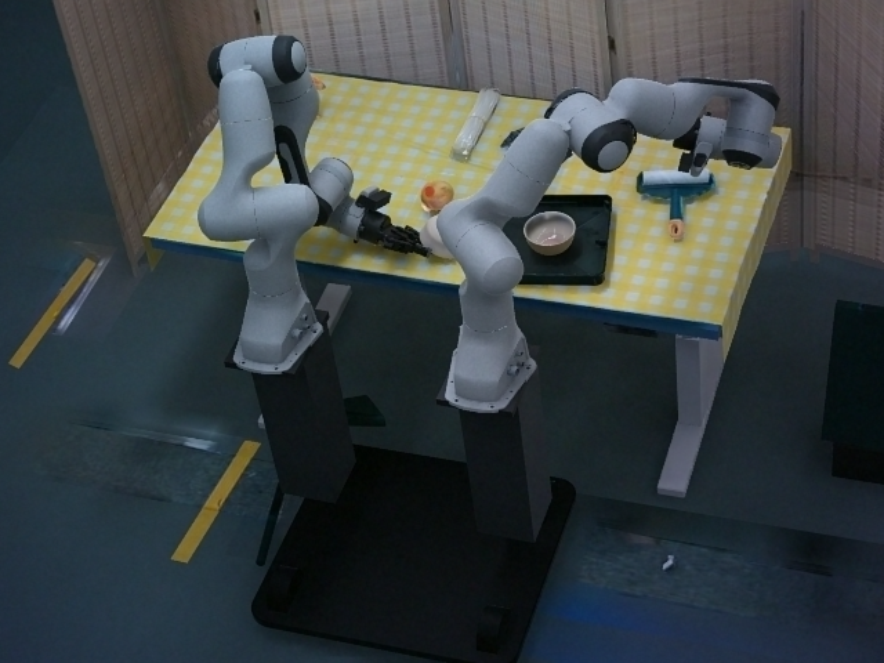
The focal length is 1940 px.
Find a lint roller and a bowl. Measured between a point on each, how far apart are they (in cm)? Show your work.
Lint roller: pixel (663, 188), depth ≈ 451.7 cm
Bowl: pixel (549, 224), depth ≈ 446.8 cm
Difference in the image plane ≈ 28.3 cm
Depth difference = 451.7 - 446.8 = 4.9 cm
Total distance = sqrt(difference in the image plane^2 + depth difference^2) = sqrt(28.3^2 + 4.9^2) = 28.7 cm
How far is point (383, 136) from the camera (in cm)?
482.2
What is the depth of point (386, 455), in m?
4.947
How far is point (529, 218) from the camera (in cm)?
453.0
